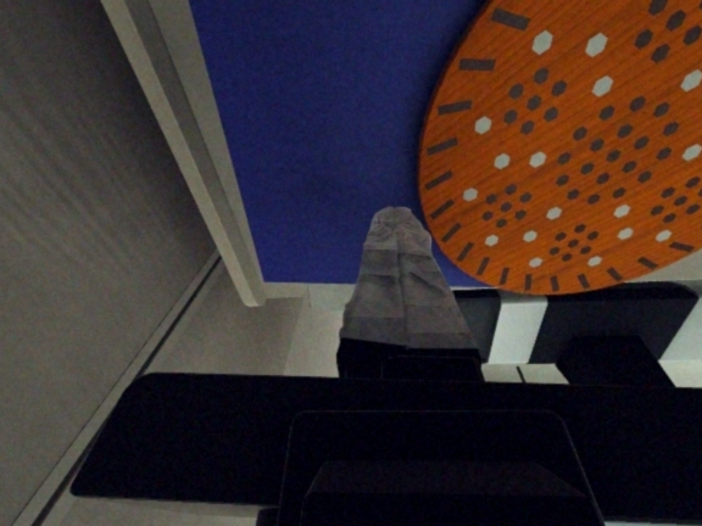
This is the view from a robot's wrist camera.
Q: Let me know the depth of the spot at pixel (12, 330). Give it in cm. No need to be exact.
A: I'd estimate 17 cm.
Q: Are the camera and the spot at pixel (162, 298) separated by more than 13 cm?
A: Yes
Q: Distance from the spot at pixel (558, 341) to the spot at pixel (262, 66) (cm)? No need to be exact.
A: 54 cm or so.
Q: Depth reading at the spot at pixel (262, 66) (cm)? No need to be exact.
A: I'd say 12 cm.
